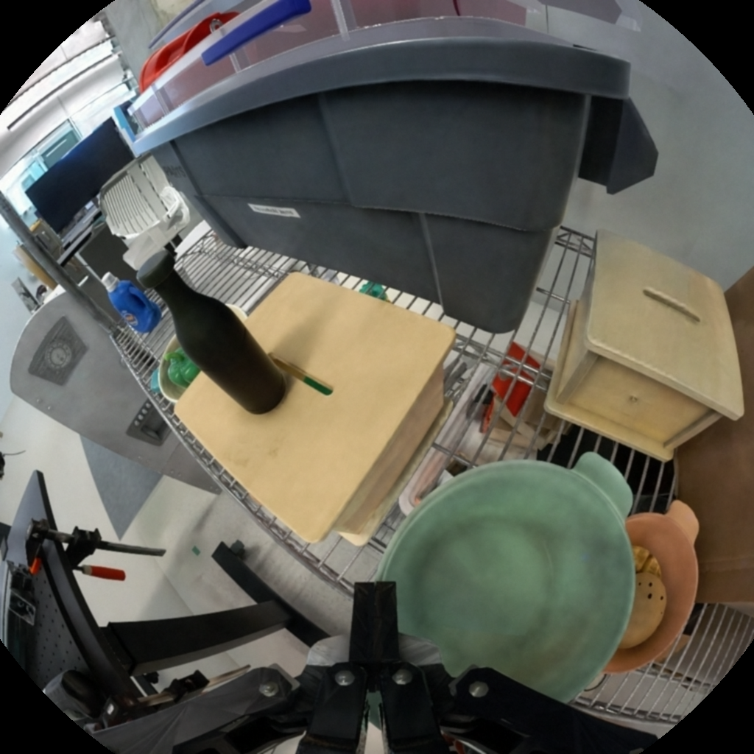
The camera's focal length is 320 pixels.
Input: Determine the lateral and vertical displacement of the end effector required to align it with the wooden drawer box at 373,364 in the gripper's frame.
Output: 0.1 inches left, 3.2 inches up
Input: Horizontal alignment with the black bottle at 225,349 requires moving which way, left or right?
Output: left
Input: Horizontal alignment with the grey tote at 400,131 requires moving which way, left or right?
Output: right
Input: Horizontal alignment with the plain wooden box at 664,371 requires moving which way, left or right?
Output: right
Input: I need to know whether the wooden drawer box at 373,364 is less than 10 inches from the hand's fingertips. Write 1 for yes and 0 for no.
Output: 1
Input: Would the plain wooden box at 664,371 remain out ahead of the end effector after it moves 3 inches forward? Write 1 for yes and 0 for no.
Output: 0
